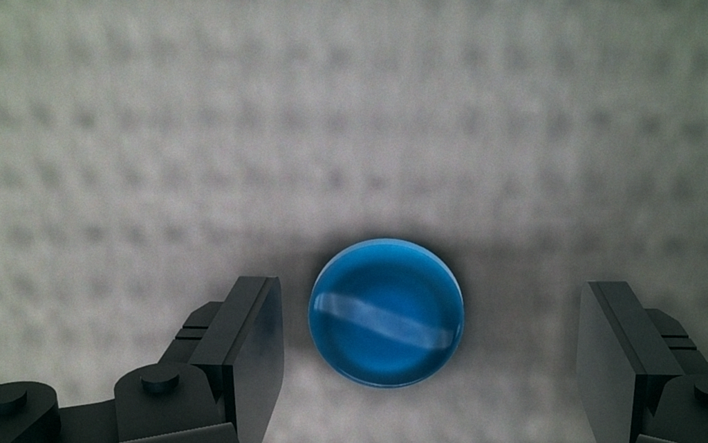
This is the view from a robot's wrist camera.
### Looking at this photo, what's the depth of point (78, 406)?
[1] 53 millimetres
[2] 553 millimetres
[3] 115 millimetres
[4] 252 millimetres
[3] 115 millimetres

### Estimate how far from the lens point (652, 361) is.
[1] 116 millimetres
[2] 53 millimetres
[1] 116 millimetres

### Give the depth of point (201, 310) relative to the camera.
[1] 255 millimetres
[2] 145 millimetres
[2] 145 millimetres

### between point (256, 408) and point (43, 405) which is further from camera
[1] point (256, 408)
[2] point (43, 405)
[1] point (256, 408)

### Along the viewing direction, how far away is point (614, 423)?
[1] 35 millimetres
[2] 53 millimetres
[3] 125 millimetres
[4] 81 millimetres
[3] 125 millimetres

### Estimate the camera's range to point (606, 427).
[1] 211 millimetres
[2] 345 millimetres
[3] 130 millimetres
[4] 563 millimetres
[3] 130 millimetres

